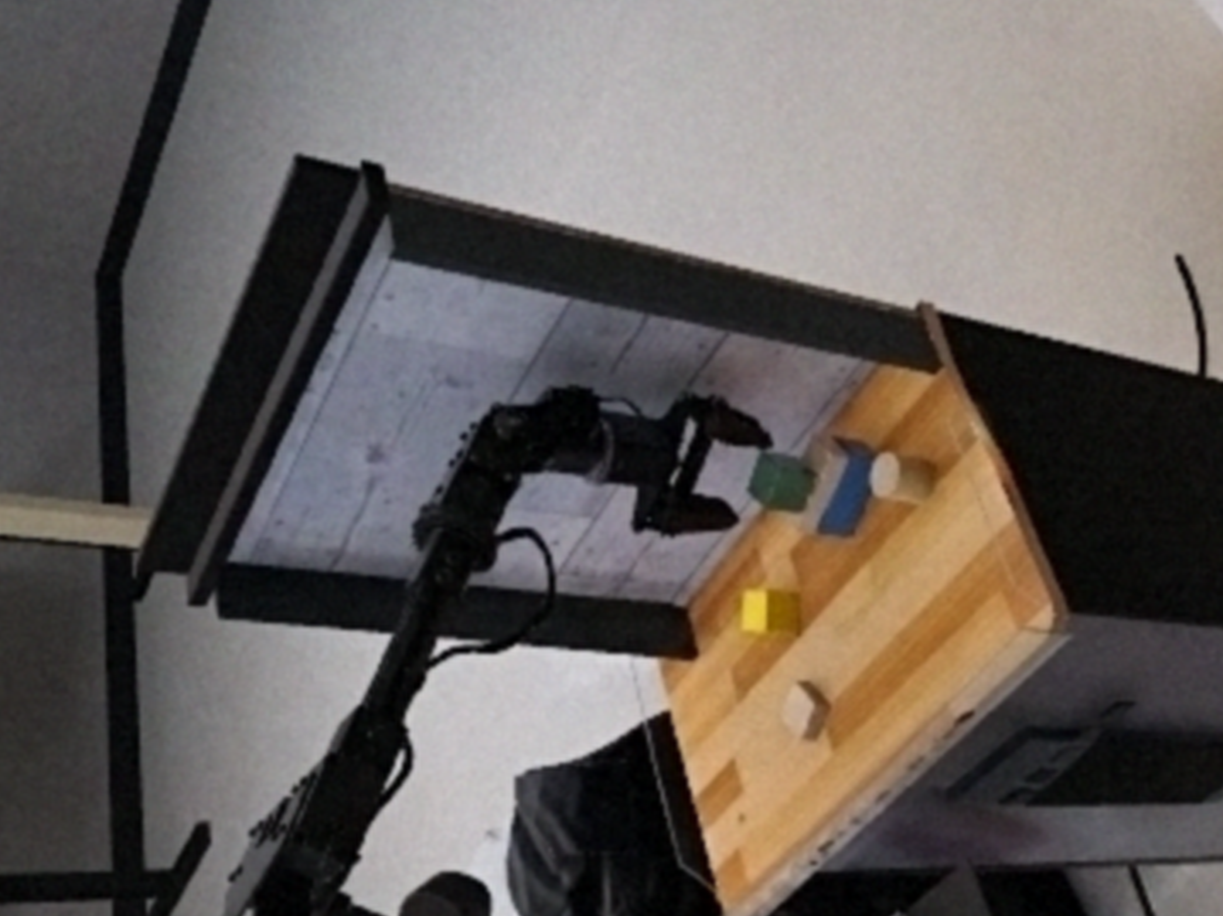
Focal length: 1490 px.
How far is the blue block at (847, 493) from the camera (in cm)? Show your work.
Actual span ≈ 6.7 cm
Endpoints: (840, 537), (856, 439)
Apparent span = √((856 − 840)² + (537 − 439)²) = 99 px
Depth = focal length × actual span ÷ apparent span = 1490 × 6.7 ÷ 99 = 100.8 cm
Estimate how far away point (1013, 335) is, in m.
1.025
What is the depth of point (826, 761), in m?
1.014
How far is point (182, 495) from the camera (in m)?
0.911
